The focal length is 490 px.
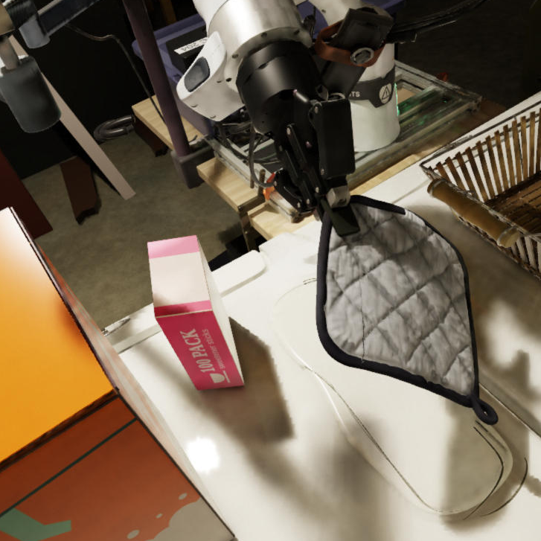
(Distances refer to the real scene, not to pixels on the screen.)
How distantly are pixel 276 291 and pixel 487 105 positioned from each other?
30.38 inches

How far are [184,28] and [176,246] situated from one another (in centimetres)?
101.2

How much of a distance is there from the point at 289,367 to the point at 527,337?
26.1 centimetres

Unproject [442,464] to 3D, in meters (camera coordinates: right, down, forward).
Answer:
(0.159, 0.180, 0.451)

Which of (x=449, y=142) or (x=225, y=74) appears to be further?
(x=449, y=142)

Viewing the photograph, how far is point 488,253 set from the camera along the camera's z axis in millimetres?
623

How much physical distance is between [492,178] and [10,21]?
63.9 cm

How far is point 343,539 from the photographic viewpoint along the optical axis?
1.389 ft

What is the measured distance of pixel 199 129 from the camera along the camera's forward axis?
118.9cm

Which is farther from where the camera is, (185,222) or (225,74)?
(185,222)

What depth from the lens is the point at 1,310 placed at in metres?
0.27

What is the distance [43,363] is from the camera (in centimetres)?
25.3

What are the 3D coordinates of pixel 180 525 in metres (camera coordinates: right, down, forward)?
(-0.068, 0.191, 0.363)

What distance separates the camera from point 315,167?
40.9 cm

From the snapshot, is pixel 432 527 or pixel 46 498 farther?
pixel 432 527

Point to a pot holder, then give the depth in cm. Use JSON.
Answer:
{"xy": [423, 310], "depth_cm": 40.7}

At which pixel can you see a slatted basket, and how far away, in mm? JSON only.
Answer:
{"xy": [507, 242], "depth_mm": 455}

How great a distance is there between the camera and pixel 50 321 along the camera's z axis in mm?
266

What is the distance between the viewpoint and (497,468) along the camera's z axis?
1.448 ft
